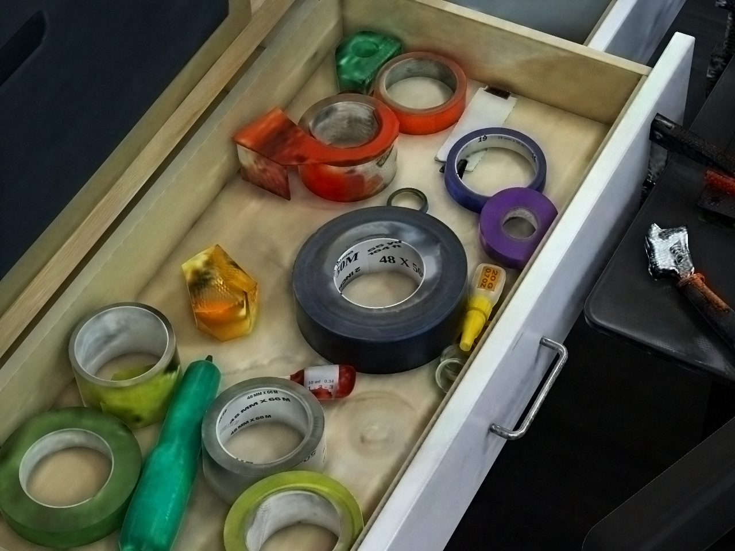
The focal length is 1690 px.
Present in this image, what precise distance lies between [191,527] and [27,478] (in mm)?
146

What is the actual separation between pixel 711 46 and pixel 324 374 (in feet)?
4.950

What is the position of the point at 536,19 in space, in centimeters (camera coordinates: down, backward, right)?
(-27.9, -184.0, 18.5)

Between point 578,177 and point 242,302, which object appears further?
point 578,177

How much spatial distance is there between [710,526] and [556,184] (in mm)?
794

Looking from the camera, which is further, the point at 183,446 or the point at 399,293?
the point at 399,293

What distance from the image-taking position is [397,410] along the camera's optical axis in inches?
55.69

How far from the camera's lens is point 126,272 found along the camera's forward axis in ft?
4.814

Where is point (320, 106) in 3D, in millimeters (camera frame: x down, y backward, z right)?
(-158, -1580, -44)

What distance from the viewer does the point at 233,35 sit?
1.486 metres

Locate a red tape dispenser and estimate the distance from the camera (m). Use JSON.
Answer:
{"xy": [266, 165], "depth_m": 1.550}

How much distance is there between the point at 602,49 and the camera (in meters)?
1.742

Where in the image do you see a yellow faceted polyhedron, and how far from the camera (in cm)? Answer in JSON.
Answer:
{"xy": [236, 298], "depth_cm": 144.0}

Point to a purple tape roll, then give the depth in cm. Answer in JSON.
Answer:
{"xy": [543, 211], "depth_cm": 150.9}

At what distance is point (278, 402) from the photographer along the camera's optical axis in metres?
1.387

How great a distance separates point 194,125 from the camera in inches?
72.47

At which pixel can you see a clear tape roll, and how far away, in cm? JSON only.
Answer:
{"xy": [277, 403], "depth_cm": 138.8}

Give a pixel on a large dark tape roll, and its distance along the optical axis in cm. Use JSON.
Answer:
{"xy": [343, 338], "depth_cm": 140.9}

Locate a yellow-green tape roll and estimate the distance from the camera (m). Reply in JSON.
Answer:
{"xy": [331, 512], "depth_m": 1.313}

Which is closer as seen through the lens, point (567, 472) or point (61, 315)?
point (61, 315)

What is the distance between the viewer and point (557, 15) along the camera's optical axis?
1.843 meters

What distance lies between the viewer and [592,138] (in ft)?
5.265

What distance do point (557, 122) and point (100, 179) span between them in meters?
0.482
